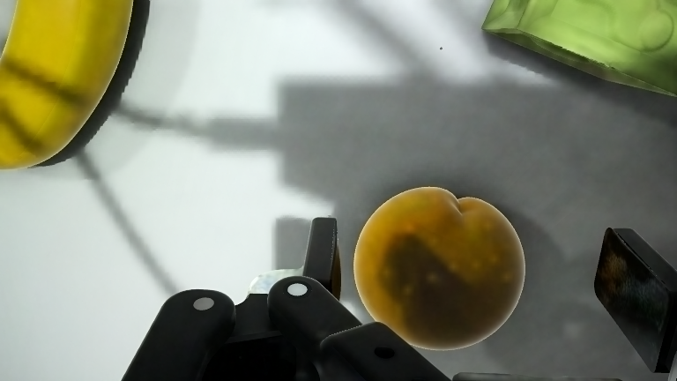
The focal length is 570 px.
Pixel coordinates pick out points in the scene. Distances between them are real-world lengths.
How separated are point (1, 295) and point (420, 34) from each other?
21.3cm

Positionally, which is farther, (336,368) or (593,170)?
(593,170)

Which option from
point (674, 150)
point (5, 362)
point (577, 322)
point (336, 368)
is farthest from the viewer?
point (5, 362)

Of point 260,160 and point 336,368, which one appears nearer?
point 336,368

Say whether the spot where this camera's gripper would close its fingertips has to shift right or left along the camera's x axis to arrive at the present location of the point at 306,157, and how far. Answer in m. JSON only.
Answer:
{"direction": "left", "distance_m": 0.051}

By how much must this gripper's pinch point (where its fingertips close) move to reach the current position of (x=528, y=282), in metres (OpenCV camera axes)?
(0.042, 0.025, 0.067)

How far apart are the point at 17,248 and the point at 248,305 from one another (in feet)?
0.565

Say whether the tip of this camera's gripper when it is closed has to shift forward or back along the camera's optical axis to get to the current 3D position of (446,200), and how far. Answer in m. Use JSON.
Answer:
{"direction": "forward", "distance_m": 0.026}

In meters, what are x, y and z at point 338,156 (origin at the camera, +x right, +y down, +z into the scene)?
(0.000, -0.014, 0.228)

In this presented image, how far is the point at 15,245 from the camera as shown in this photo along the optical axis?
24.6 cm

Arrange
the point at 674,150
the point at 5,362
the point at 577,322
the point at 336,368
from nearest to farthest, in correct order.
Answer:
the point at 336,368 → the point at 674,150 → the point at 577,322 → the point at 5,362

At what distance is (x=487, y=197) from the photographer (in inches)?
9.03

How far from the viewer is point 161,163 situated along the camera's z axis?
23.3 centimetres

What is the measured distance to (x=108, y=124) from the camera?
22.9 cm

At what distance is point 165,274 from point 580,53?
0.600ft

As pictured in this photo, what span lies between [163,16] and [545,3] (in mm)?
138

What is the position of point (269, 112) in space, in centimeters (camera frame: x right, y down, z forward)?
(-2.7, -3.1, 22.5)

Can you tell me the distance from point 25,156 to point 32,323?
3.58 inches

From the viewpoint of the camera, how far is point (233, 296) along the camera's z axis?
0.247m

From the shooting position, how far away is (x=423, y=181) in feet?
0.751

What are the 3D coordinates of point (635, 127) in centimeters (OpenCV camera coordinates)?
(11.4, -2.4, 21.9)

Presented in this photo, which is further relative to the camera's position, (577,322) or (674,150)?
(577,322)

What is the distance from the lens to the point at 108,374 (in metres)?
0.261

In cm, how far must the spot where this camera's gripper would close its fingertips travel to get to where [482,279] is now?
2.0

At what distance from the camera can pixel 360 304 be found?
0.804 feet

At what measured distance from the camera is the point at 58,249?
245 millimetres

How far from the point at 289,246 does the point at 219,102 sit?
0.066 m
